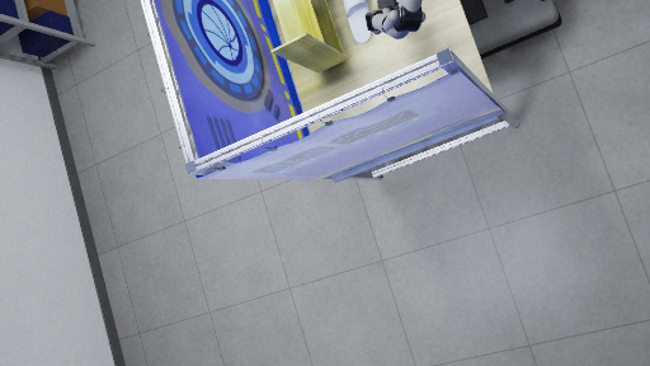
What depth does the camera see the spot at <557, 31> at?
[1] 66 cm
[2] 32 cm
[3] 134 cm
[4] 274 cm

4

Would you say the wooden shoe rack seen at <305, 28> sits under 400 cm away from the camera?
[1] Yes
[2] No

1

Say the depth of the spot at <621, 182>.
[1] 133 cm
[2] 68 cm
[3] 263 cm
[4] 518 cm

3

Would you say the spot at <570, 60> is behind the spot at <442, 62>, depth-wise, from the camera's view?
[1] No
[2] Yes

2

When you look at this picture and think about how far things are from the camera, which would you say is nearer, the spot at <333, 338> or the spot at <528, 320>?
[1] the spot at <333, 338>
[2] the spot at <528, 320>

2

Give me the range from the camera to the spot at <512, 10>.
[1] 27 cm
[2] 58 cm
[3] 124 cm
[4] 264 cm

4

